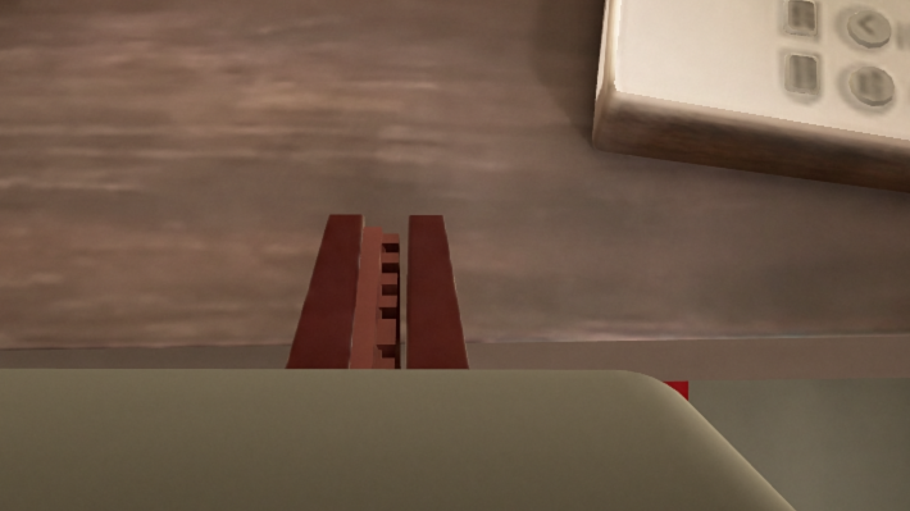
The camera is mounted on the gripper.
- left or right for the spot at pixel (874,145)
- Right.
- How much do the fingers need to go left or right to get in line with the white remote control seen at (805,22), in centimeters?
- Right 8.5cm.
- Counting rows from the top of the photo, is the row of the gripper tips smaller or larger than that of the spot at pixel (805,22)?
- Larger.
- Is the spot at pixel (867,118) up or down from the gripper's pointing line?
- Down.
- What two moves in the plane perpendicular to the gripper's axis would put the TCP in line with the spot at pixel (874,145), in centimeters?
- Right 9.6cm, down 2.1cm.
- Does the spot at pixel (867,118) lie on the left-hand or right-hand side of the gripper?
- Right.
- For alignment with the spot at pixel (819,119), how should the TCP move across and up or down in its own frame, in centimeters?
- Right 8.4cm, down 1.6cm.
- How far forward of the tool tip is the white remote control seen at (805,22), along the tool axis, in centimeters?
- 10.7cm.
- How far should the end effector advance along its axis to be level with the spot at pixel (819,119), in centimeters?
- 8.9cm.
